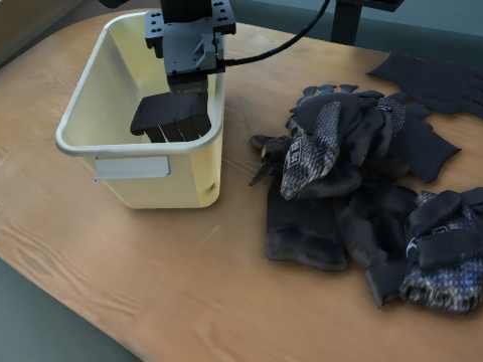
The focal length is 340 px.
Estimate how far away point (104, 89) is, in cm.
47.3
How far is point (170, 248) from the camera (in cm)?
44.4
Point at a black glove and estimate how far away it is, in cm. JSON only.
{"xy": [366, 239], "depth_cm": 37.2}
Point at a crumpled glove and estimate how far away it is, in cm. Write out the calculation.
Position in the image: (304, 149)
Opposite edges: (289, 149), (339, 152)
Size in pixels = √((339 − 289)² + (152 − 149)²) = 50 px
Real size ≈ 5.8 cm
Distance from the camera = focal length × real size / size in pixels = 340 × 5.8 / 50 = 39.4 cm
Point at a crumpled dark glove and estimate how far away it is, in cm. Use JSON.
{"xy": [371, 123], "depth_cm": 42.3}
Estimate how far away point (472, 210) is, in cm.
38.1
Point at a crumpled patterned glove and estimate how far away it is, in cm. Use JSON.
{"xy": [469, 261], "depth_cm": 34.8}
